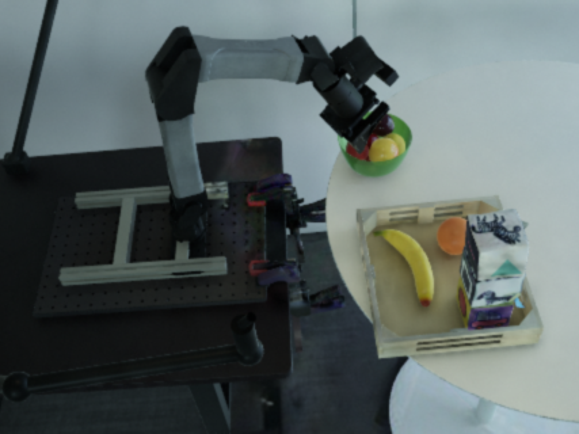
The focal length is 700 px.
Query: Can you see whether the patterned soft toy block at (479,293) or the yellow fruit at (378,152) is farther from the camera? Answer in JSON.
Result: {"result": "yellow fruit"}
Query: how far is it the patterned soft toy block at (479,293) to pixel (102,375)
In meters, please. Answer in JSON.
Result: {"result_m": 0.62}
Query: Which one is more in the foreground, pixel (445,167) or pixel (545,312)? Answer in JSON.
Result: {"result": "pixel (545,312)"}
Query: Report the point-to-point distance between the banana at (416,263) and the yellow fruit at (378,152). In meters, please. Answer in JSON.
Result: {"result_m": 0.25}
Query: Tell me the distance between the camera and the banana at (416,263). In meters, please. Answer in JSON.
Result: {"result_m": 1.31}
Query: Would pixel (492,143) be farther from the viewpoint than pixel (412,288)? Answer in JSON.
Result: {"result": true}
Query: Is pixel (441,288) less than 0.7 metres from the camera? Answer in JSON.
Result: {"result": false}
